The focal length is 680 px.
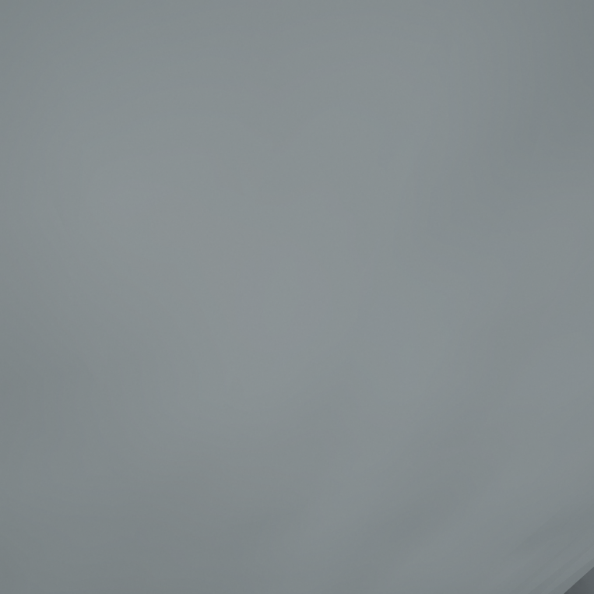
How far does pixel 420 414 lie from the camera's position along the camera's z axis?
368 mm

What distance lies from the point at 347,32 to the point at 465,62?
42mm

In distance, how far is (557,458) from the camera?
512 mm

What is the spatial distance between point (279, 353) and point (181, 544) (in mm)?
172

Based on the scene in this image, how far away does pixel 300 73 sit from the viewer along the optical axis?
0.591 ft

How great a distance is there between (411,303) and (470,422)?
0.487 ft

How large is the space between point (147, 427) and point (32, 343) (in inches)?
3.01

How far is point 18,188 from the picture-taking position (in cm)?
17.6

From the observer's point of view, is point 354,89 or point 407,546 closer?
point 354,89

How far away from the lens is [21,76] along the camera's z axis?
155 mm

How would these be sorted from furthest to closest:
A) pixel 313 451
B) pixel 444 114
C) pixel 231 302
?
pixel 313 451 → pixel 231 302 → pixel 444 114

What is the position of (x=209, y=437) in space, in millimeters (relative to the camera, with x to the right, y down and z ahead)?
(-39, 64, 308)

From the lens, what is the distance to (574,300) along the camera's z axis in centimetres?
33.0

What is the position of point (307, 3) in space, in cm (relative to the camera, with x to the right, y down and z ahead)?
(0.2, -7.2, 16.6)

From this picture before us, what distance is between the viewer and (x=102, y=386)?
0.252 metres

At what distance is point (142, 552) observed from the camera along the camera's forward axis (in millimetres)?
376

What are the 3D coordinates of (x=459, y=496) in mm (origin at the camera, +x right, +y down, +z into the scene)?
(119, 146, 498)

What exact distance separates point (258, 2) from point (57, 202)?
75 millimetres

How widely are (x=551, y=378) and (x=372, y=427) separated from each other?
0.376ft

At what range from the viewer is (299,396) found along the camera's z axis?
1.010 ft

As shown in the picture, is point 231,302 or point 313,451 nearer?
point 231,302

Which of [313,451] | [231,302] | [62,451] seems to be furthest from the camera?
[313,451]

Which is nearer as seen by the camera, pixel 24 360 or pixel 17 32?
pixel 17 32
